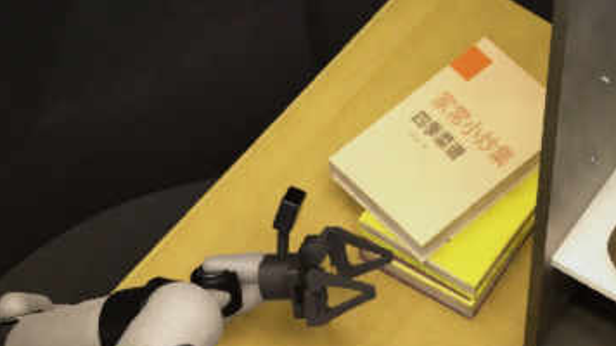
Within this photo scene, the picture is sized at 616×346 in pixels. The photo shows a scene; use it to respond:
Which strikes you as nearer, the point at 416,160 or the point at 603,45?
the point at 603,45

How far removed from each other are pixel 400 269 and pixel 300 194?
0.769 ft

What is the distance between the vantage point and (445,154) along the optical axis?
9.150 feet

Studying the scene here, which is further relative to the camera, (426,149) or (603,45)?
(426,149)

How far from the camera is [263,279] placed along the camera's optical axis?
8.725 ft

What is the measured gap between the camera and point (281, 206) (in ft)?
8.592

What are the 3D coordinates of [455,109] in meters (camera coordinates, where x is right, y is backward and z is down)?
(0.185, -2.822, -0.079)

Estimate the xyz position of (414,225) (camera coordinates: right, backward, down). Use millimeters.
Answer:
(129, -2739, 64)

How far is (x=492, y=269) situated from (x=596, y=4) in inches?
28.69

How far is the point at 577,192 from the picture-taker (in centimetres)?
241.7

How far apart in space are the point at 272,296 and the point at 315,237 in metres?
0.091

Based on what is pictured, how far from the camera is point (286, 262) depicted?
2658 millimetres

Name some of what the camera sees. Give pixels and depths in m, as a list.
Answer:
- beige book (426, 203): 2.755 m
- yellow book (469, 263): 2.759 m

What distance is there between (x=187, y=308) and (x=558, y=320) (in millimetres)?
619

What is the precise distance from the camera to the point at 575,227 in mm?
2485

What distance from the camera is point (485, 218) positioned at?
279.0 cm

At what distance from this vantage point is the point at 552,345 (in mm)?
2633

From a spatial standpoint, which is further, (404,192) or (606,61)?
(404,192)
